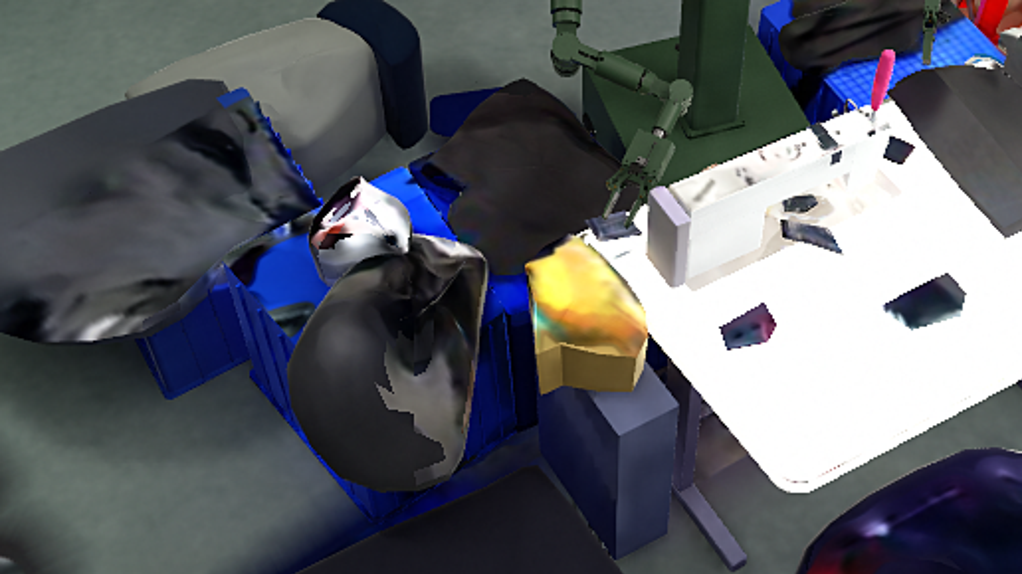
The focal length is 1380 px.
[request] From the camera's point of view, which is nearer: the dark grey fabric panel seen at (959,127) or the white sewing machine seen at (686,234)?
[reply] The white sewing machine is closer to the camera.
